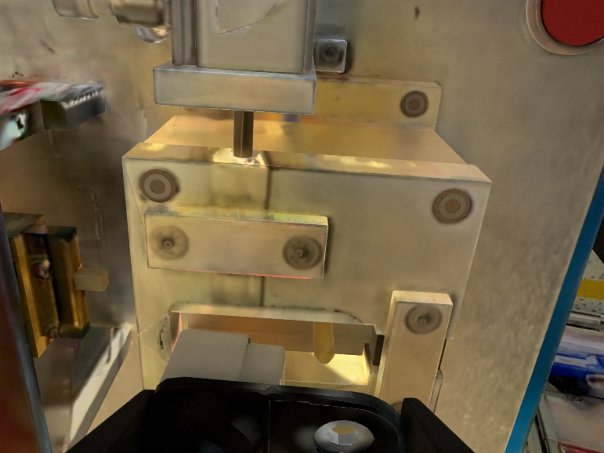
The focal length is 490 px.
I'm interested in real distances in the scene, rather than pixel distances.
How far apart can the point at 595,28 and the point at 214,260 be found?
5.13 inches

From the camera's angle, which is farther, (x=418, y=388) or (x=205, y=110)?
(x=205, y=110)

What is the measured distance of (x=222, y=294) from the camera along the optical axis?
0.389 feet

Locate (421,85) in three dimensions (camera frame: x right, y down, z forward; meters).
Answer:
(0.036, -0.043, 0.151)

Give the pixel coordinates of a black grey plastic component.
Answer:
(202,425)

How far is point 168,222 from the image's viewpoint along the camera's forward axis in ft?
0.345

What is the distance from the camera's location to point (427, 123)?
0.153 m

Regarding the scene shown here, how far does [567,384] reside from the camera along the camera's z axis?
1.065 m

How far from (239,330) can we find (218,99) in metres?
0.118

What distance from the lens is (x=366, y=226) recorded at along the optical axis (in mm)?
111

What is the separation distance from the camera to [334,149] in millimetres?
123

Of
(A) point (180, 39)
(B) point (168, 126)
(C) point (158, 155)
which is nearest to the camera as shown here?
(A) point (180, 39)

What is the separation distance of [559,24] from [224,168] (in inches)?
4.38

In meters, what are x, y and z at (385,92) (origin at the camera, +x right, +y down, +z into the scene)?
(0.025, -0.041, 0.149)

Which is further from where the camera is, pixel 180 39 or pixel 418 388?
pixel 418 388

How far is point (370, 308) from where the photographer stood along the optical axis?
12.0cm

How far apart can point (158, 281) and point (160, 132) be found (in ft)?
0.127

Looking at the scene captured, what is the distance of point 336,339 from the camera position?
18.6 centimetres
